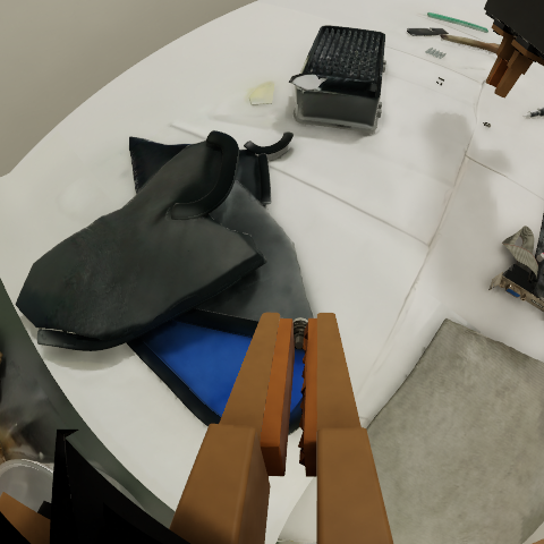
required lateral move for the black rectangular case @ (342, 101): Right.
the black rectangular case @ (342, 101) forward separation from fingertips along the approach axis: 27cm.
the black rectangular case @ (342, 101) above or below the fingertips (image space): Above.
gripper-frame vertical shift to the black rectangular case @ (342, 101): Up: 7cm.
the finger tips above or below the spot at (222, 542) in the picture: Above.
